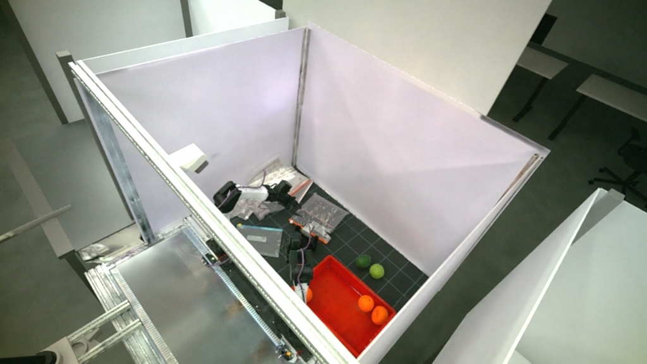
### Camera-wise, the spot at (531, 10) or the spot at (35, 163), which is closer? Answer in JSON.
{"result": "spot at (531, 10)"}

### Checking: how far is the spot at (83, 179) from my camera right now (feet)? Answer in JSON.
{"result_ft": 6.6}

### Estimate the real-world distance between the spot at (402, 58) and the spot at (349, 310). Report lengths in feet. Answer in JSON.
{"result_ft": 4.0}

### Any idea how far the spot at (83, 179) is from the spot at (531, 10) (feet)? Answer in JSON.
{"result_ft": 7.8}

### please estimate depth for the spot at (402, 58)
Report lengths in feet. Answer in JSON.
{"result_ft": 4.7}

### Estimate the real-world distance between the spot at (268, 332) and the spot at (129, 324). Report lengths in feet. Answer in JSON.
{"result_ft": 2.0}

